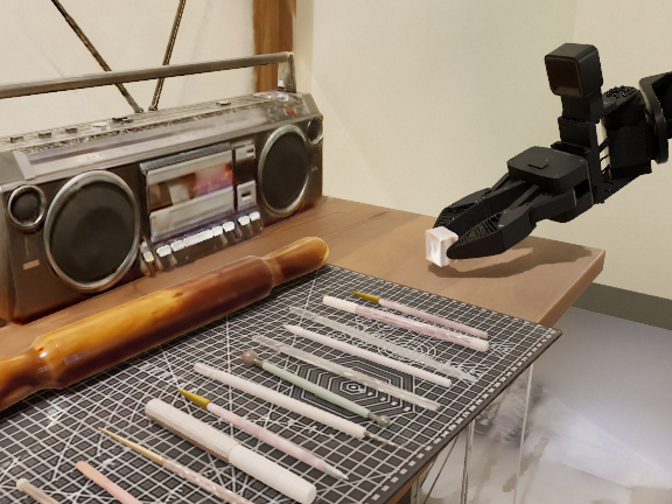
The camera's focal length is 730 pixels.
Out of the small shiny square block @ (434, 247) and the point at (224, 405), which is closer in?
Of the small shiny square block @ (434, 247) and the point at (224, 405), the shallower in depth is the point at (224, 405).
Compare the depth of the grey boombox radio @ (179, 177) and the wooden rolling pin @ (70, 354). Which is farther?
Comparing the wooden rolling pin @ (70, 354) and the grey boombox radio @ (179, 177), the more distant object is the grey boombox radio.
Which is nearer in depth, the point at (215, 63) or the beige marker @ (214, 436)?
Out of the point at (215, 63) and the beige marker @ (214, 436), closest to the camera is the beige marker @ (214, 436).
In terms of distance to the camera, which is greater: the point at (343, 401) or the point at (172, 226)?
Of the point at (343, 401) and the point at (172, 226), the one with the larger depth is the point at (172, 226).
what is distance between the beige marker @ (214, 436) and the point at (172, 452)
Report lengths in millimeters.
As the crow flies, the beige marker @ (214, 436) to the point at (172, 452) is 30 mm.
